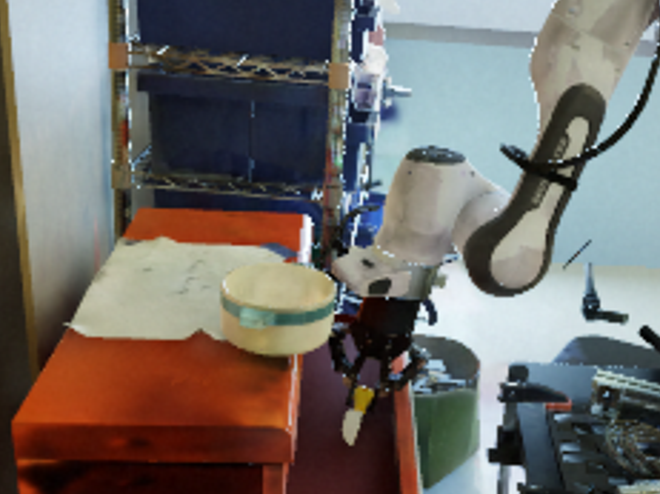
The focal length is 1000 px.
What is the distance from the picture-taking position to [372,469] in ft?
3.896

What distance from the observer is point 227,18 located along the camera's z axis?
156.7 cm

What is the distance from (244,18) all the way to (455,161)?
0.544 meters

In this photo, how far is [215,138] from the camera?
160.6cm

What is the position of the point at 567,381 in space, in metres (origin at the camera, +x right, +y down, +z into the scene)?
(0.373, 0.211, 1.538)

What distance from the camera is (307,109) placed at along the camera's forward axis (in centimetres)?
156.9

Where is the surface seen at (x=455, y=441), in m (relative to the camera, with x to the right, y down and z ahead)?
(0.325, 0.503, 2.555)

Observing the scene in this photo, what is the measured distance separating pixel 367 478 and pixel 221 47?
742 millimetres

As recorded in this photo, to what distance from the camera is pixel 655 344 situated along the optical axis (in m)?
1.347

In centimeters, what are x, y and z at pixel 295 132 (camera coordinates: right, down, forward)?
(-5.1, -17.8, 158.6)

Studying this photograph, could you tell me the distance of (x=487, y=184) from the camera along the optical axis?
1.198 m

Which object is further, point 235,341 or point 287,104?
point 287,104

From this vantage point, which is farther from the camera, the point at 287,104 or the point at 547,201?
the point at 287,104

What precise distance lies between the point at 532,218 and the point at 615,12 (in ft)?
0.807

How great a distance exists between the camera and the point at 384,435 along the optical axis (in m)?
1.258

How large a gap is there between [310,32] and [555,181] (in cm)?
59.6

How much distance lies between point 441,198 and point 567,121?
17.2cm

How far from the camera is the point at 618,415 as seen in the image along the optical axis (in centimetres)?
141.4

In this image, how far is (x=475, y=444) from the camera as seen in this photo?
8.731 feet

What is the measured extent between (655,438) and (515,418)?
0.695 feet
